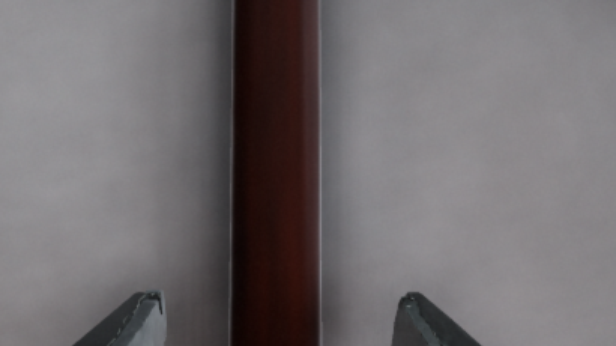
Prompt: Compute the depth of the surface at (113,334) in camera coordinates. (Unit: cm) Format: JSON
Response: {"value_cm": 7.9}

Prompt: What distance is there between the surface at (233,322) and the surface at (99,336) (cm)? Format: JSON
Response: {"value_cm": 2.5}

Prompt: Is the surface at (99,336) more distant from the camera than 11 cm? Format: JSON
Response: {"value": false}

